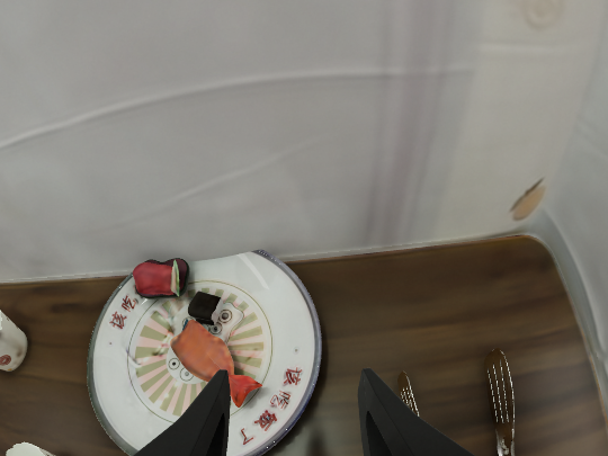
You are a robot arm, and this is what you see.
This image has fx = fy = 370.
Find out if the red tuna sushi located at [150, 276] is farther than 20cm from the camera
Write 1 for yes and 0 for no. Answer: 1
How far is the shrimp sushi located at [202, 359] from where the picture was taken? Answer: 23.1cm
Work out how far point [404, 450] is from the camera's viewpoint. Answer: 7.3cm
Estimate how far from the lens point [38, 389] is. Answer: 25.6cm
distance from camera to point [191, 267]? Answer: 30.4cm
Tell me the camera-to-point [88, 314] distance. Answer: 30.3cm
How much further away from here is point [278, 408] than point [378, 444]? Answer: 12.3cm
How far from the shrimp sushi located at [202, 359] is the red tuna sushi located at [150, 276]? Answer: 9.0cm
